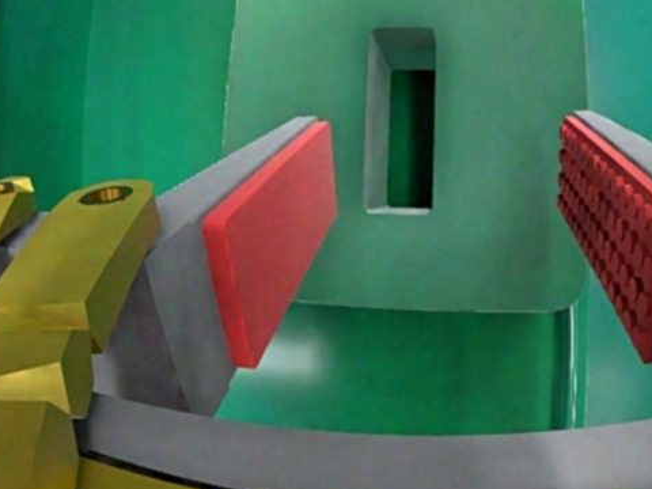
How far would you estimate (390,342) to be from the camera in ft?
0.622

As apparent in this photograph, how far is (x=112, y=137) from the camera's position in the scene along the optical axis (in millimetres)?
213

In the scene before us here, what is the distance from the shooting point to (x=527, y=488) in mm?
21

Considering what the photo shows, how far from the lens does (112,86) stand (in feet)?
0.692

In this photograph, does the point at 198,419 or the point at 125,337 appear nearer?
the point at 198,419

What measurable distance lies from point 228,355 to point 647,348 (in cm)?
5.3

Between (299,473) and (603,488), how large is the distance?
1.4 cm

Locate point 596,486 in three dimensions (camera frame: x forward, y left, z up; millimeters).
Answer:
(20, -12, -12)

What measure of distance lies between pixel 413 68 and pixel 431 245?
0.253 ft

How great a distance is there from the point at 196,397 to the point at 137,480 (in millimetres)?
34

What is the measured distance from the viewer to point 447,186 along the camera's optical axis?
130 mm

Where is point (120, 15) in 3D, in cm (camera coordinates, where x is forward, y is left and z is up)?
(20.8, 10.1, 10.1)

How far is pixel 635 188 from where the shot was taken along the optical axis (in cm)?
5.6

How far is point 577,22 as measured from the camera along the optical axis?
116 millimetres

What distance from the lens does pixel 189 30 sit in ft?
0.651

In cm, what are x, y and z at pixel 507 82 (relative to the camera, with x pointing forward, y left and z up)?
(12.3, -4.8, 4.3)

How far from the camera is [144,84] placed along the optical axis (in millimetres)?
206
